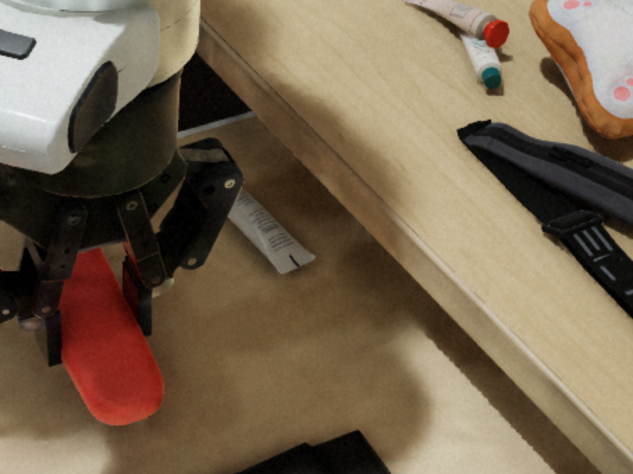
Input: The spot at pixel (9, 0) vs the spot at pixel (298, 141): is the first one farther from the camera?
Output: No
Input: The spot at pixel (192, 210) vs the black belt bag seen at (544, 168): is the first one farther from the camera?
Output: No
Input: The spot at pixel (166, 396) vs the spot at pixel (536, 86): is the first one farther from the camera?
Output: No
